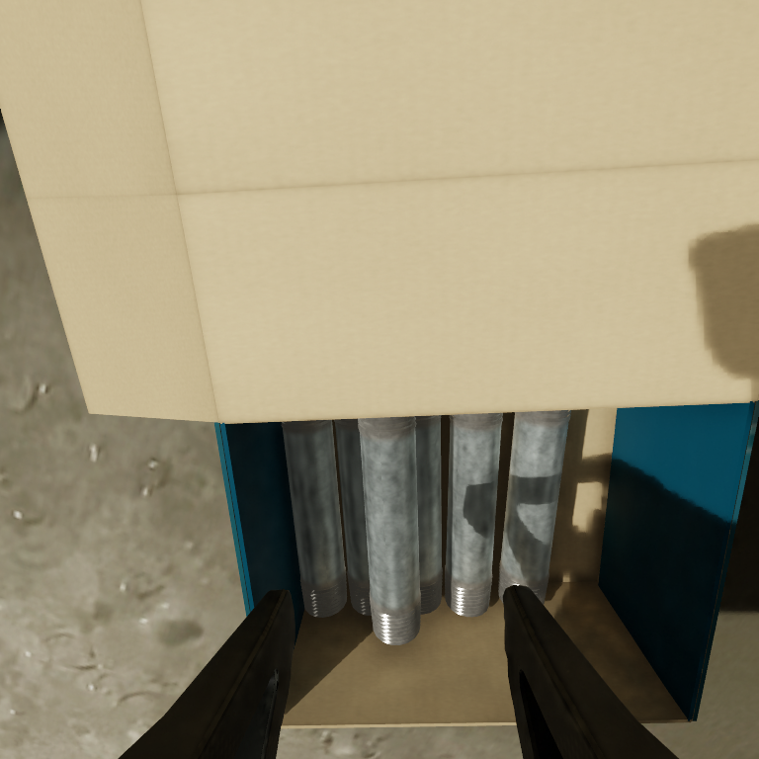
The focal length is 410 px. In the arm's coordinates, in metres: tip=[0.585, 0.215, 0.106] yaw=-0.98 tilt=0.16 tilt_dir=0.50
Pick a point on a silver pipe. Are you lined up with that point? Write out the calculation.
Silver pipe: at (328, 601)
Going straight down, the gripper lands at: (394, 500)
Gap right in the picture ~ -0.028 m
Gap up in the picture ~ -0.057 m
Picture right, in the arm's axes = (cos(yaw), sin(yaw)) = (cos(-0.98), sin(-0.98)) = (0.557, -0.830)
Picture up, in the arm's axes = (-sin(yaw), cos(yaw)) = (0.830, 0.557)
Move = gap right * picture right + gap up * picture up = -0.028 * (0.557, -0.830) + (-0.057) * (0.830, 0.557) = (-0.063, -0.009) m
New position = tip + move = (0.585, 0.215) + (-0.063, -0.009) = (0.522, 0.206) m
Distance to move = sqrt((-0.063)**2 + (-0.009)**2) = 0.064 m
Lined up (within 0.02 m)? 0.064 >= 0.02, so no
